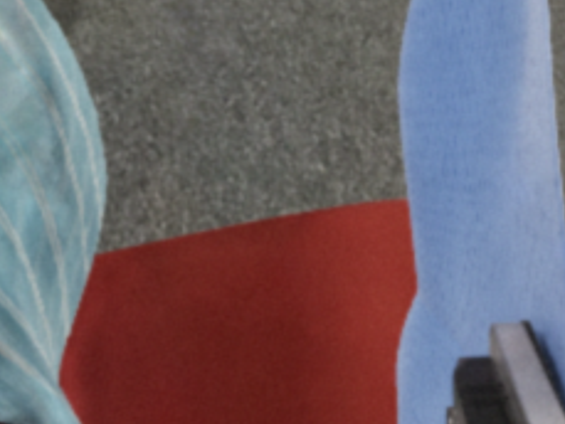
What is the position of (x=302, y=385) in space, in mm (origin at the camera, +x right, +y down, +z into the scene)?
(16, 141, 863)

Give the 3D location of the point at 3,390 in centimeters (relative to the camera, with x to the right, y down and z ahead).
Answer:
(-12.3, 7.9, 48.0)

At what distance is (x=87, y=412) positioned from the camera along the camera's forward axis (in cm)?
84.9

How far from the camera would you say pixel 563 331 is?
0.141 m

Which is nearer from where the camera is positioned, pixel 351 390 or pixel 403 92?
pixel 403 92

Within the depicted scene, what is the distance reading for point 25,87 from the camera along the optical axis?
67.3cm

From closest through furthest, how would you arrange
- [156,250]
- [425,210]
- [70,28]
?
1. [425,210]
2. [156,250]
3. [70,28]

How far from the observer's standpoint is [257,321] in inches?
35.55

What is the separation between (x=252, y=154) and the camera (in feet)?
5.364

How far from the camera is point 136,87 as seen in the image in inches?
66.88

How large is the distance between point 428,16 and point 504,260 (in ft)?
0.266

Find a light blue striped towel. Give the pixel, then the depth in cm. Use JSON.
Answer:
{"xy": [13, 255], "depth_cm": 62.0}

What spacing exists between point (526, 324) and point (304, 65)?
64.80 inches

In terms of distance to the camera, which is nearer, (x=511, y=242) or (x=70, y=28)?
(x=511, y=242)

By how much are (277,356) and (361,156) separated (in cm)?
81.6

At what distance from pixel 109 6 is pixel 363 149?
51.4cm

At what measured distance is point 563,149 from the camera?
172.9 centimetres

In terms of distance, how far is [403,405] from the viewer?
0.279 m
